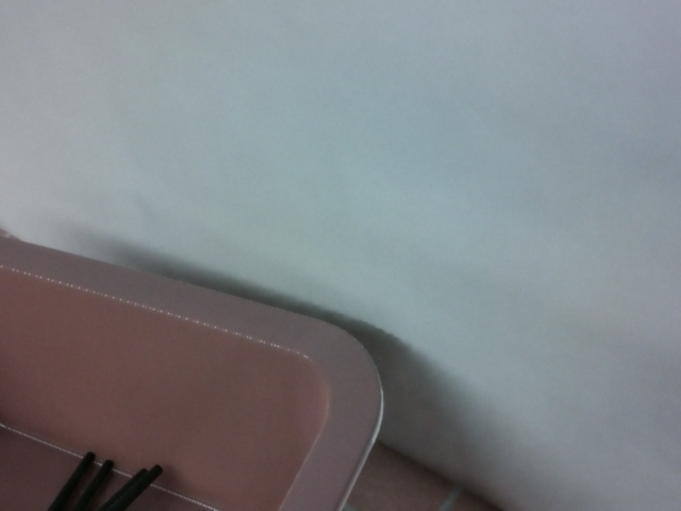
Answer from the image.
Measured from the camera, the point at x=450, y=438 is 30.4 cm away.
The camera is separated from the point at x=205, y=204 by 30.4 cm.
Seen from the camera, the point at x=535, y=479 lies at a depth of 28.5 cm.
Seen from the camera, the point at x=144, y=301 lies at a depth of 29.3 cm.
